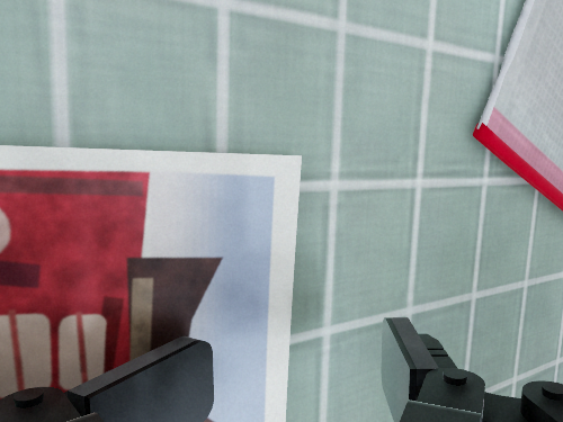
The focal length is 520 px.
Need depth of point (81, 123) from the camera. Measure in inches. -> 4.7 inches
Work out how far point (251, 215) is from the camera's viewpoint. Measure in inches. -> 5.7 inches
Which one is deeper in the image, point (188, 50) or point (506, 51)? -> point (506, 51)
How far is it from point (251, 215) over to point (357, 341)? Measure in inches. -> 2.6 inches
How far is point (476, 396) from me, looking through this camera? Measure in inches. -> 3.9 inches
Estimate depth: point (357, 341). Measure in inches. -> 7.0 inches
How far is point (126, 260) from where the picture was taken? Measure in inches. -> 5.0 inches
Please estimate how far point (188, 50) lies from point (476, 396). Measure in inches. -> 4.1 inches
